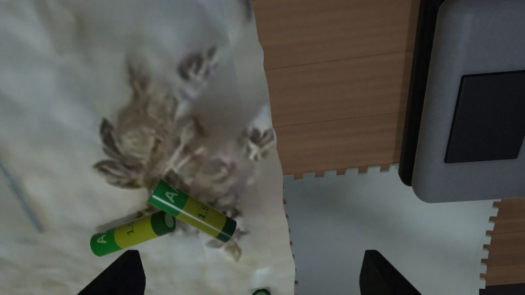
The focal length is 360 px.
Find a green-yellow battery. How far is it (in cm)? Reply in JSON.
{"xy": [197, 219], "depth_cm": 19.4}
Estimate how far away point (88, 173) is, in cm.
19.5
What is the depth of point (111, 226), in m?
0.216
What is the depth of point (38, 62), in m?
0.162
